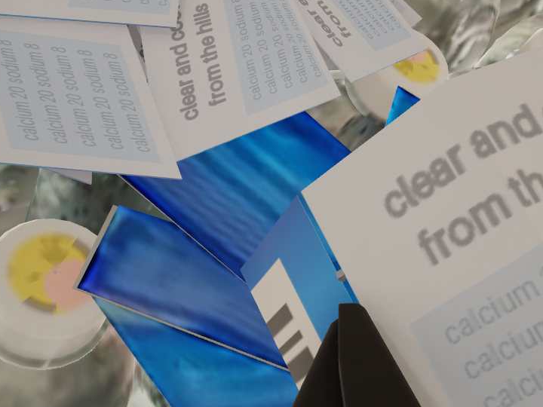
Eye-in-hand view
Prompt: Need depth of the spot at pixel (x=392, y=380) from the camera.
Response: 3 in.

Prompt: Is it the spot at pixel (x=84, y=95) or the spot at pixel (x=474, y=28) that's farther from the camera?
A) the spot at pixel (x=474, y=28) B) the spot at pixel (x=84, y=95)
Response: A

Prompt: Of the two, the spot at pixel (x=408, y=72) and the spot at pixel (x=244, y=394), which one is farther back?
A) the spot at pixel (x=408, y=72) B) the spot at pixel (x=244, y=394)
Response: A

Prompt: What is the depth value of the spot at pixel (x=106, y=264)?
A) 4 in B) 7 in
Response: B

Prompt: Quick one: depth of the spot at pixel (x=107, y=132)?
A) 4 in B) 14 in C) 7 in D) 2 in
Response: C

